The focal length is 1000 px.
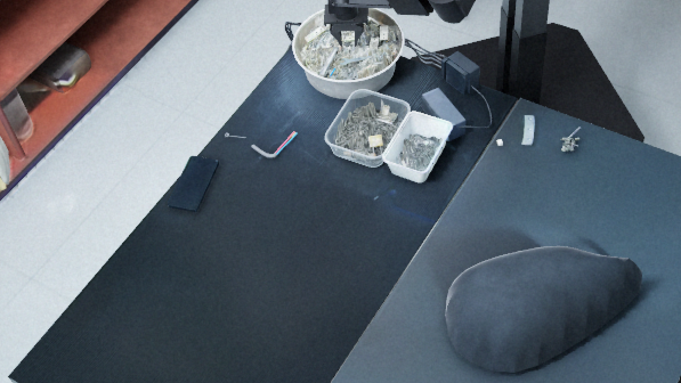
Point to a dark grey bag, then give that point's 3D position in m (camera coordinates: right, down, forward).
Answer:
[557,307], at (0.416, 0.222, 1.937)

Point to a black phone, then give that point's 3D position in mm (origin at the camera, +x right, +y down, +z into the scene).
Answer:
(191, 181), at (-354, -23, 2353)

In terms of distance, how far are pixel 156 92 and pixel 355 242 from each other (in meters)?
1.60

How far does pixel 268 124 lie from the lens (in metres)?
2.46

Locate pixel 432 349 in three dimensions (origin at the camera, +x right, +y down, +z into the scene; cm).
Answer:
(18.8, 32.1, 204.6)

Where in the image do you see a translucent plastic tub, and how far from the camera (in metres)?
(391,102), 2.413 metres

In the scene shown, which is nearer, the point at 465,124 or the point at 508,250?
the point at 508,250

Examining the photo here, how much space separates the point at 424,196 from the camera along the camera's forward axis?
2.29m

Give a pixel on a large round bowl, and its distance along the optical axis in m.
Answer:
[341,89], 2.437 m

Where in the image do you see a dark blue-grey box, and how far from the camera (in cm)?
(430, 103), 239.2 cm

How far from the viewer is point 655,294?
2.08 m

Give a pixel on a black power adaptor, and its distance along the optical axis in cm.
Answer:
(457, 78), 243.9 cm

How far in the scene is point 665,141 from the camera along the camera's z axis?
325.8 centimetres

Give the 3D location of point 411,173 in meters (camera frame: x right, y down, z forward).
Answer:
(0.161, -0.040, 2.283)

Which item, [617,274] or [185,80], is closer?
[617,274]

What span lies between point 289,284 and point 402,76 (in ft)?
2.17

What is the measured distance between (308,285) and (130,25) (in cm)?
187.3

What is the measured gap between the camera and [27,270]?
3.14 meters

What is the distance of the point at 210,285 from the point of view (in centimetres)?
218.2

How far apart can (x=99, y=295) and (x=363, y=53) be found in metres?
0.86

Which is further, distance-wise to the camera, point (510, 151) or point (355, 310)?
point (510, 151)

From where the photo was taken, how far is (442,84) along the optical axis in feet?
8.19

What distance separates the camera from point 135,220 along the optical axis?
3.23m
